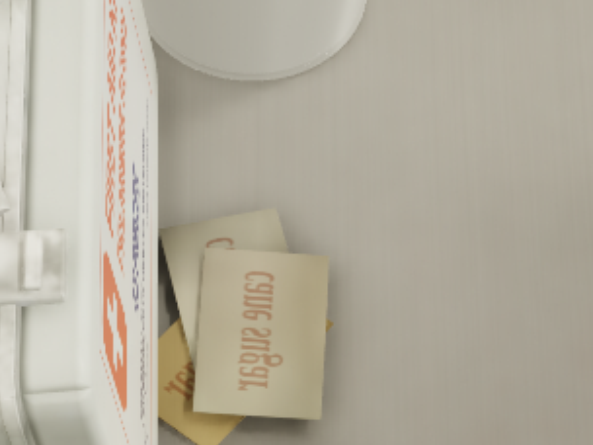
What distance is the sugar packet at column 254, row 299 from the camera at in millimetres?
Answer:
Looks like 870 mm.
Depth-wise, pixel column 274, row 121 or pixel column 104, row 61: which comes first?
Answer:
Pixel column 104, row 61 is in front.
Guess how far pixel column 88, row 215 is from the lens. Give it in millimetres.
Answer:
Close to 742 mm.
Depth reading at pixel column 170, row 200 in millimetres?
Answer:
Somewhere near 902 mm.
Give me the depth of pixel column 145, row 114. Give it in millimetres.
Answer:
875 mm, roughly.
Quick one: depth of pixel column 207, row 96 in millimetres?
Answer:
The depth is 926 mm.
